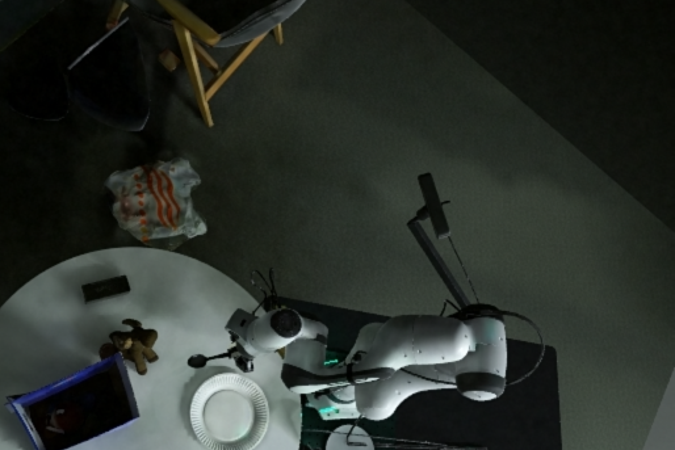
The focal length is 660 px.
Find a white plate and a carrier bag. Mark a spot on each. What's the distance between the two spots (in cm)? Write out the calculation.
White plate: at (233, 400), depth: about 185.0 cm
Carrier bag: at (143, 213), depth: about 294.9 cm
Gap across the image: about 77.6 cm
Depth gap = 294.9 - 185.0 = 109.9 cm
Total distance = sqrt(gap across the image^2 + depth gap^2) = sqrt(77.6^2 + 109.9^2) = 134.5 cm
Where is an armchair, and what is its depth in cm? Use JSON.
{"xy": [209, 12], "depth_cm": 310.8}
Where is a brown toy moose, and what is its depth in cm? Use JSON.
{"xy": [143, 344], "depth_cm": 164.9}
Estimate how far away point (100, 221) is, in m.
2.999
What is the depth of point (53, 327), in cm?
176.0
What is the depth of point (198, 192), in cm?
318.8
